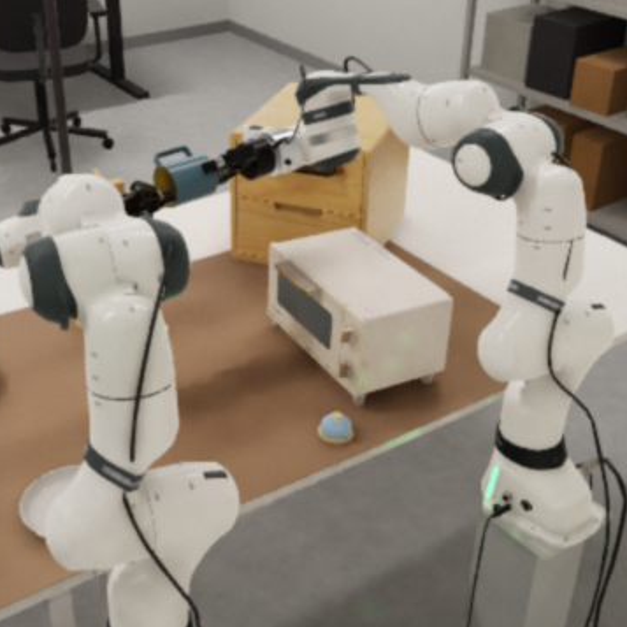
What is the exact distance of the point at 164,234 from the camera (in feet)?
4.140

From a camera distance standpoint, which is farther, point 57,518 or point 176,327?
point 176,327

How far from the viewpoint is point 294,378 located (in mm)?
2022

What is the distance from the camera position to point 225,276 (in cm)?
237.3

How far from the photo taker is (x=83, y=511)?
1.239m

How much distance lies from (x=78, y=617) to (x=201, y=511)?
1.302 metres

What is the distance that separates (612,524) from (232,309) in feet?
4.134

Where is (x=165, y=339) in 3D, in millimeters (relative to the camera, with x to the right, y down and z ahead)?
(-180, 32, 1218)

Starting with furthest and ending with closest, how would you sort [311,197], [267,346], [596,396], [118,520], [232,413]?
[596,396], [311,197], [267,346], [232,413], [118,520]

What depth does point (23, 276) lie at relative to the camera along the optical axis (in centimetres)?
121.2

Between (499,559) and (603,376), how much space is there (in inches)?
63.43

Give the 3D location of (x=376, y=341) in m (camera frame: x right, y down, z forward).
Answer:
(0.118, 0.052, 1.876)

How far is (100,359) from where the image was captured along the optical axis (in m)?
1.187

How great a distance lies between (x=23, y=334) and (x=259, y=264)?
1.988ft

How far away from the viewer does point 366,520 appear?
274.6cm

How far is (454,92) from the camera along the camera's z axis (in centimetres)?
165.6

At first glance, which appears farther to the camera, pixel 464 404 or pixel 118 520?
pixel 464 404
